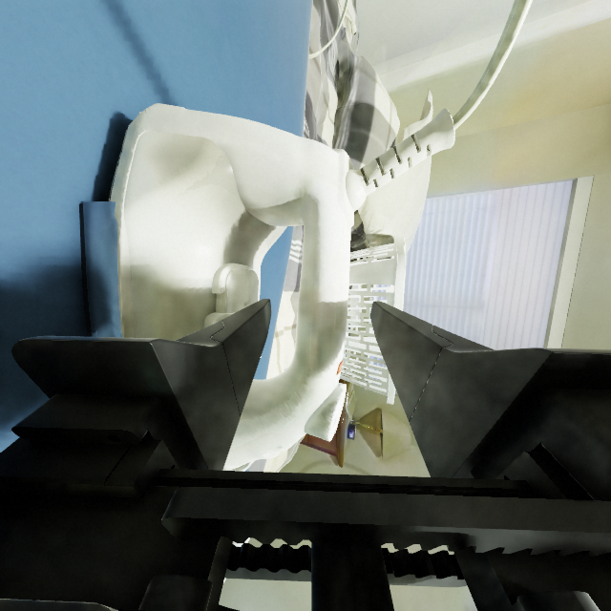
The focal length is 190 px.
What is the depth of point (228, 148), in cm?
8.9
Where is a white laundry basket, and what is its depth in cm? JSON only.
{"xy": [397, 266], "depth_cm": 49.1}
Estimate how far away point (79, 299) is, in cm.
10.1
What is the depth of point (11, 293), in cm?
8.2
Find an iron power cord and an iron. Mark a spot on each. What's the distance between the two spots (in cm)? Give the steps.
Iron power cord: pixel (414, 149), depth: about 8.5 cm
Iron: pixel (218, 227), depth: about 11.2 cm
Difference across the image: about 10.0 cm
Depth difference = 11.2 - 8.5 = 2.7 cm
Total distance = sqrt(difference across the image^2 + depth difference^2) = sqrt(10.0^2 + 2.7^2) = 10.4 cm
